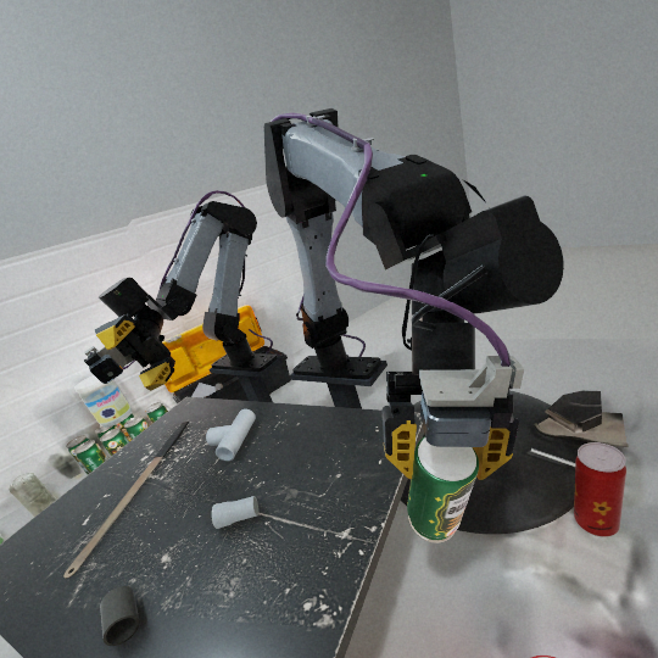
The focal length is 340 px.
The red can at pixel column 606, row 492 sits 0.447 meters from the camera.
The real-world distance between the spot at pixel column 269, row 174 and the red can at pixel column 606, row 492 is approximately 0.638 meters.
The spot at pixel column 463, row 300 appears at a camera distance of 0.261 meters.
